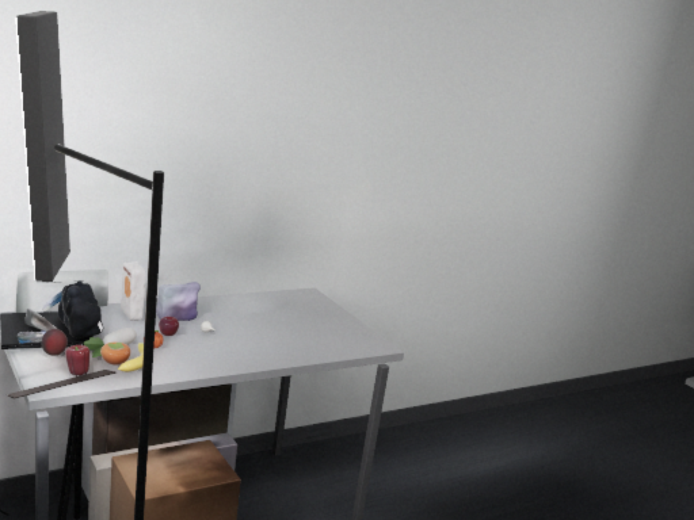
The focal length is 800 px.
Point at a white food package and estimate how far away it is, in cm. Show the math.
Position in the image: (137, 275)
Endpoints: (132, 320), (134, 261)
Apparent span = √((134 - 132)² + (320 - 261)²) = 59 px
Real span ≈ 19.4 cm
Distance = focal length · real span / apparent span = 800 · 19.4 / 59 = 263.1 cm
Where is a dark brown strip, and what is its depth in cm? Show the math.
Position in the image: (12, 394)
Endpoints: (8, 396), (111, 371)
Apparent span = √((111 - 8)² + (396 - 371)²) = 106 px
Real span ≈ 29.8 cm
Distance = focal length · real span / apparent span = 800 · 29.8 / 106 = 224.9 cm
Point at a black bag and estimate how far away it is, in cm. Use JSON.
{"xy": [80, 317], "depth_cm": 236.6}
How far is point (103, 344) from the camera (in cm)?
236.3
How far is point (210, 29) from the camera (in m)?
2.570
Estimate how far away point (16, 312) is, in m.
2.566
